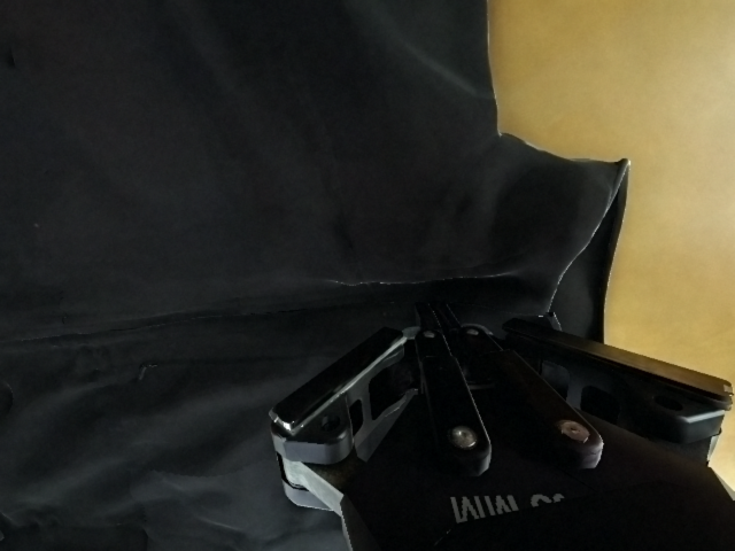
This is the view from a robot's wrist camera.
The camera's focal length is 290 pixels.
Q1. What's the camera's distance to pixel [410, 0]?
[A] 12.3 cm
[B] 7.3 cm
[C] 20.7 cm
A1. A

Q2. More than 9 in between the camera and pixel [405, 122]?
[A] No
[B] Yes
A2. A

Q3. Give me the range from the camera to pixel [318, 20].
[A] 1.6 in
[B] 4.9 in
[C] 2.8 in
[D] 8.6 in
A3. B

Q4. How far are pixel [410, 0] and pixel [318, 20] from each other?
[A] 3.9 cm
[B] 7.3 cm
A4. A

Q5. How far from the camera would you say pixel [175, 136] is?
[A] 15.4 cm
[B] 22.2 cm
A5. A

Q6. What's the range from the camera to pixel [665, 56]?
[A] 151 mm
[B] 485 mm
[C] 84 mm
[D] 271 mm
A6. A

